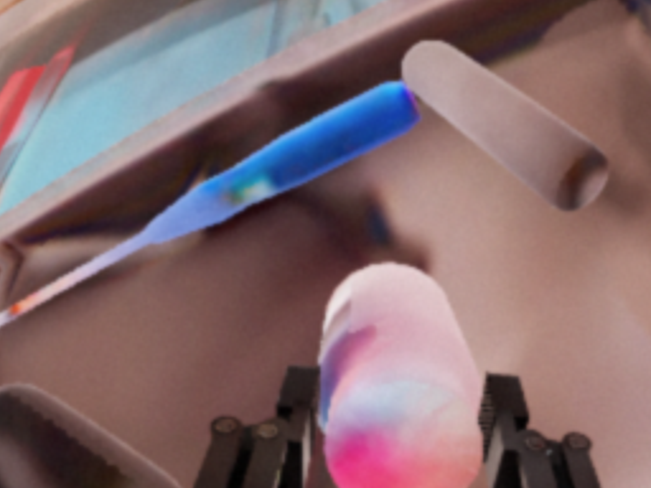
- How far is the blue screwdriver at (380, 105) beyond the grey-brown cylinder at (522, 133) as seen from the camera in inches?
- 2.5 inches
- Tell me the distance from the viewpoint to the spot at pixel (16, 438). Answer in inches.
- 8.5 inches
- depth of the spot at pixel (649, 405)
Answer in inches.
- 8.8 inches
